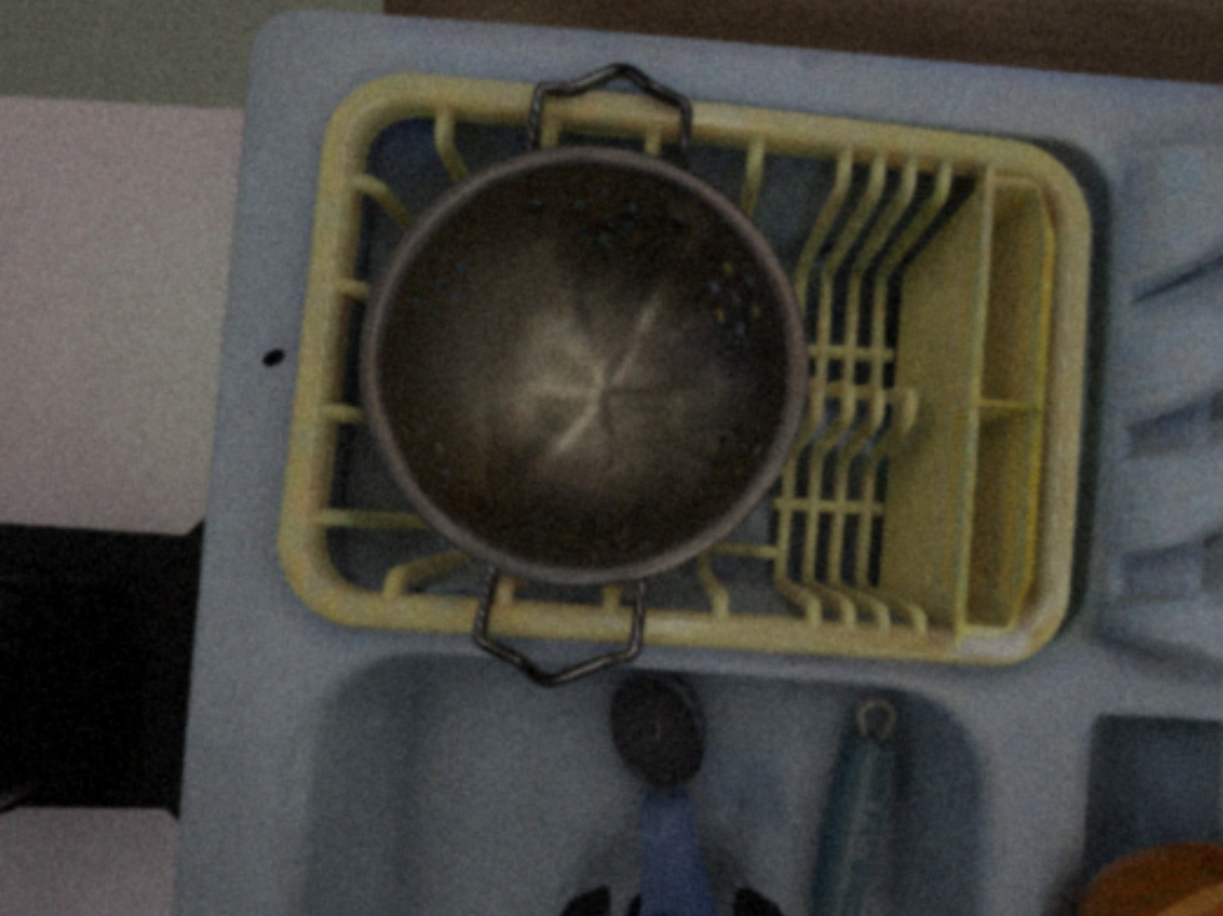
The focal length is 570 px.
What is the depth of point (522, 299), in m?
0.153
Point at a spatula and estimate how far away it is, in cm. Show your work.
Position in the image: (843, 851)
Edges: (819, 842), (875, 853)
Apparent span = √((875 - 819)² + (853 - 842)²) = 57 px
True span ≈ 1.7 cm
Distance from the camera = focal length × true span / apparent span = 570 × 1.7 / 57 = 17.0 cm
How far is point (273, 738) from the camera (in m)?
0.138
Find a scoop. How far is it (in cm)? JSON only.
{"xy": [674, 750], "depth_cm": 19.0}
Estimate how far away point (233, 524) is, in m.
0.139
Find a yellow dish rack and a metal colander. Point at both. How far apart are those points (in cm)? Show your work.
Yellow dish rack: pixel (996, 560), depth ≈ 14.4 cm
Metal colander: pixel (515, 372), depth ≈ 15.6 cm
Offset in the image plane ≈ 13.4 cm
Depth offset = 15.6 - 14.4 = 1.2 cm
Straight-line distance = √(offset in the image plane² + depth offset²) = √(13.4² + 1.2²) = 13.5 cm
